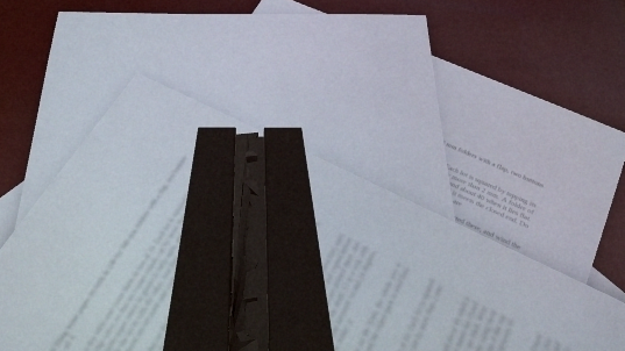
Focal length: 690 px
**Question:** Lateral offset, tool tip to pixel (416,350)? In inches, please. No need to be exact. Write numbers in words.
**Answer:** right three inches

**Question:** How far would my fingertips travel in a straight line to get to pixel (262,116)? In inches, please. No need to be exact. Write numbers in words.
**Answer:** nine inches

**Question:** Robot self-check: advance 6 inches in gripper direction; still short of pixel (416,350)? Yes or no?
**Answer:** no

